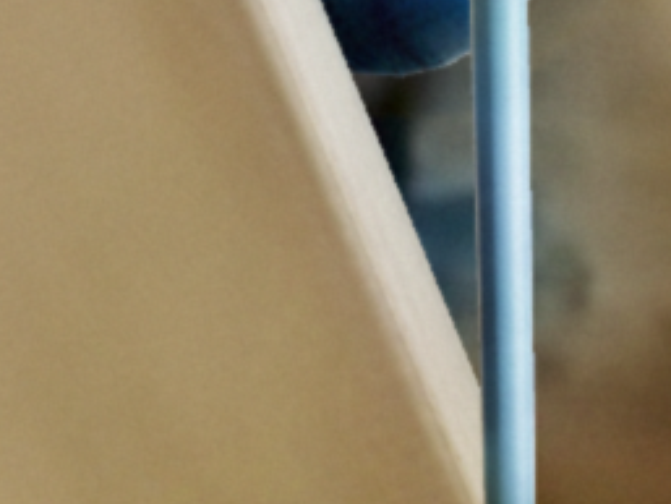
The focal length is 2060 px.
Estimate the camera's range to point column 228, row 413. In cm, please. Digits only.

24.7

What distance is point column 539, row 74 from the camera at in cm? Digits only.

28.6

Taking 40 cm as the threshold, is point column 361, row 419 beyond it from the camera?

No

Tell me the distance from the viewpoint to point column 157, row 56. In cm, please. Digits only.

23.5

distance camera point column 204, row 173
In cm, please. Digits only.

23.9

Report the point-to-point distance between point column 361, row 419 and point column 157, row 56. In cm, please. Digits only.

4.8

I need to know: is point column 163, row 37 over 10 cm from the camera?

Yes

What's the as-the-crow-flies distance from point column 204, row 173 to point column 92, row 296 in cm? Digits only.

2.1

